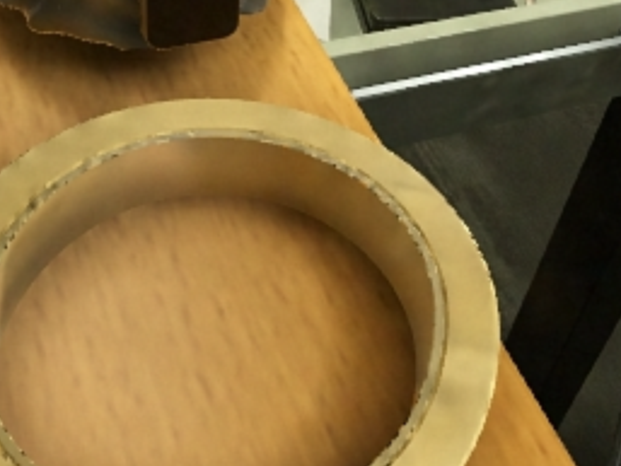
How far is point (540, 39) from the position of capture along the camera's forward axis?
0.438m

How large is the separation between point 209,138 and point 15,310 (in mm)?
49

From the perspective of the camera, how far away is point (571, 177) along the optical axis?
5.203 ft

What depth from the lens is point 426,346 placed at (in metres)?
0.180

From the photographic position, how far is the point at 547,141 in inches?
64.34

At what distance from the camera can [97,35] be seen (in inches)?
8.71

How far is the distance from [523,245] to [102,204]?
1335 mm

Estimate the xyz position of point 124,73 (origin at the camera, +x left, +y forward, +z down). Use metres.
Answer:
(0.045, 0.234, -0.039)

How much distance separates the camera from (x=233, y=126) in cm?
19.9

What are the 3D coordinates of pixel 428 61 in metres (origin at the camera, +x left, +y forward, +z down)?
(-0.052, 0.419, -0.076)

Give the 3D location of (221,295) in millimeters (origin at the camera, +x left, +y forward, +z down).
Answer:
(18, 197, 12)

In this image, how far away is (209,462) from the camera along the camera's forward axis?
17.5cm

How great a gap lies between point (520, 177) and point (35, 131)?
1.415 meters

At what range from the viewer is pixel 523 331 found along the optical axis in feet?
3.458

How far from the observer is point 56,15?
22.0cm

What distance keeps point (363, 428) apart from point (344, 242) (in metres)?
0.042
